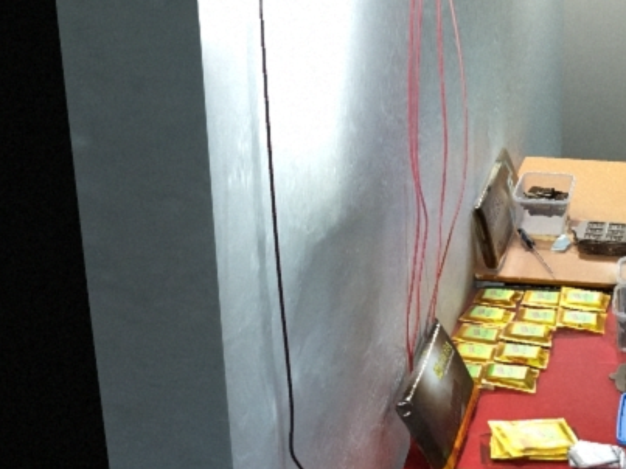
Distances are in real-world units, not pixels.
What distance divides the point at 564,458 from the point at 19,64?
1.00m

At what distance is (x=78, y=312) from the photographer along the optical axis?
1.81m

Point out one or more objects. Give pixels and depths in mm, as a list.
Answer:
- large brown chocolate pack (441, 395): 2012 mm

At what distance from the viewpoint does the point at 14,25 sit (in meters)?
1.67

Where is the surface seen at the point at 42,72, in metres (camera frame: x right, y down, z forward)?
(-0.351, -0.212, 1.682)

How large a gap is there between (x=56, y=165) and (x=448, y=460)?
28.83 inches

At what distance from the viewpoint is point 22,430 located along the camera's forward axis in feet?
6.28

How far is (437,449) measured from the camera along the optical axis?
192.3 cm

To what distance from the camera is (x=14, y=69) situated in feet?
5.55

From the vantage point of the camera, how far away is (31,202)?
5.780 ft

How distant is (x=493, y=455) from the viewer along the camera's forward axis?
1.98 metres

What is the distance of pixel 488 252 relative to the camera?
2.58 meters

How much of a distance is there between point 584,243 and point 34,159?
132.1cm

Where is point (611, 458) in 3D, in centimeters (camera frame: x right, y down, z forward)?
(45.5, 34.3, 191.9)
